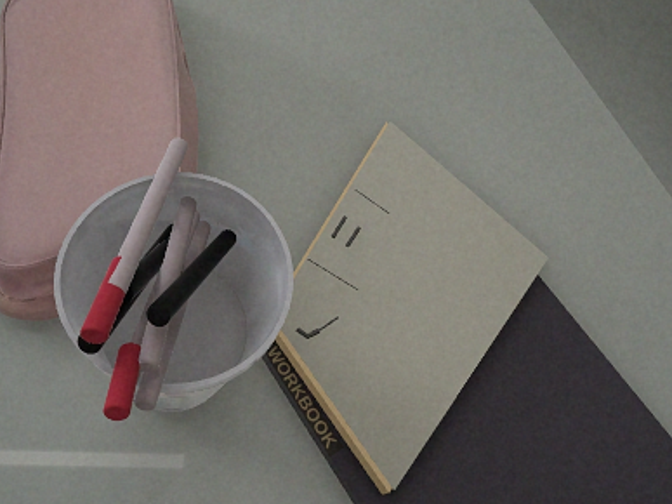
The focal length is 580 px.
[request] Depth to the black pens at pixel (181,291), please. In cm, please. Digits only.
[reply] 19
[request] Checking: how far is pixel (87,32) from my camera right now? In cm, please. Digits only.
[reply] 35
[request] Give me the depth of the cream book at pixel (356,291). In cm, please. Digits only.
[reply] 35
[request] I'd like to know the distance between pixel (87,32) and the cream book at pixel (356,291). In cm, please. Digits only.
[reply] 23
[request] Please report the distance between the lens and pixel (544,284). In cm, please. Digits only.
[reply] 40
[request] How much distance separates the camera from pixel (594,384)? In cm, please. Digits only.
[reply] 37
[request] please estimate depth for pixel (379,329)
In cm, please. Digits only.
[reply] 34
